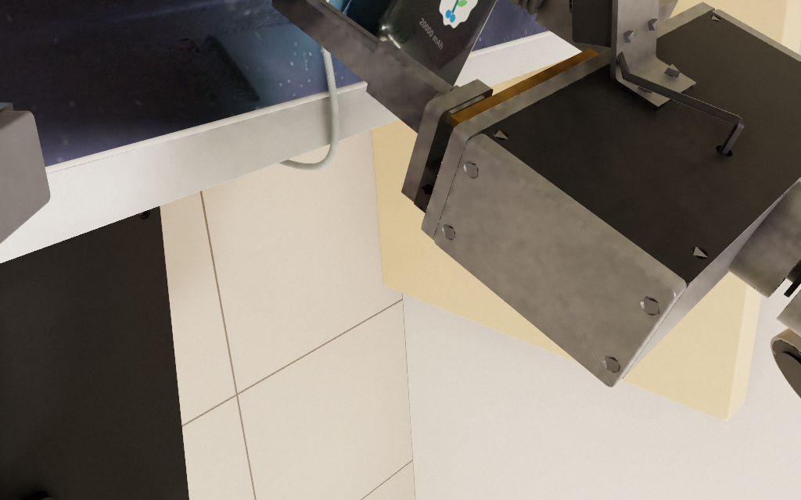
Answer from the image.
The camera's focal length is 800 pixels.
fingertip plane to pixel 476,23:
15 inches
in-hand camera vertical offset from the gripper's centerline to pixel 683,306:
3 inches down
lateral correction for pixel 476,23:
Right
fingertips to pixel 683,306 along approach axis:
4 inches
range to pixel 255,65:
16 inches
